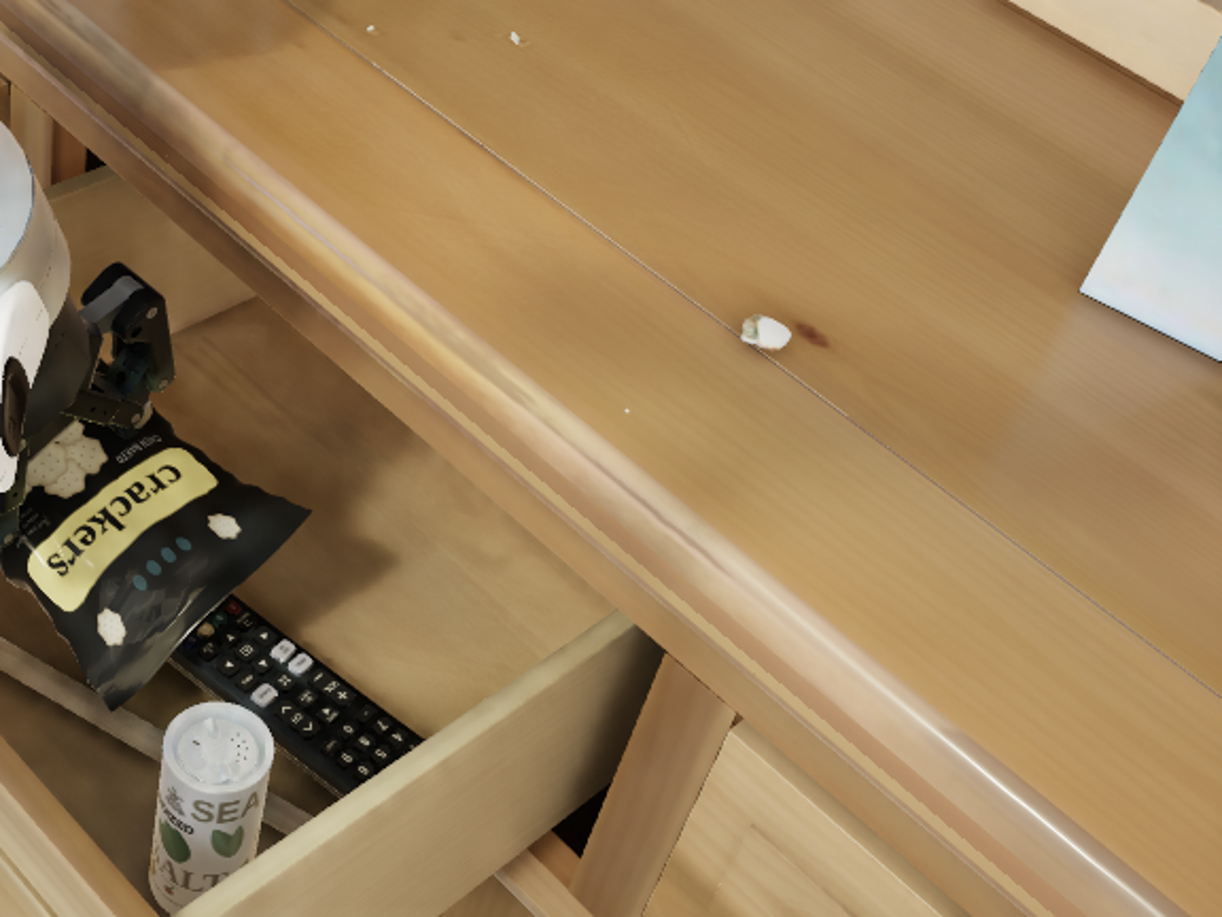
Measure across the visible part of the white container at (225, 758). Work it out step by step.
Actual size: about 3.9 cm
Edges: (157, 804), (262, 815)
Apparent size = sqrt((262 - 157)^2 + (815 - 804)^2) = 106 px
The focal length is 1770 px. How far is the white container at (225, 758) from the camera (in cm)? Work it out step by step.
Distance from the camera = focal length * actual size / apparent size = 1770 * 3.9 / 106 = 65.1 cm
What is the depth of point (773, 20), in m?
0.777
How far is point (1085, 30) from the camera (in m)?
0.796
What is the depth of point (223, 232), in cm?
75.4
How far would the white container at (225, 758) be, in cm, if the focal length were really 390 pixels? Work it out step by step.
Distance from the camera = focal length * actual size / apparent size = 390 * 3.9 / 106 = 14.3 cm
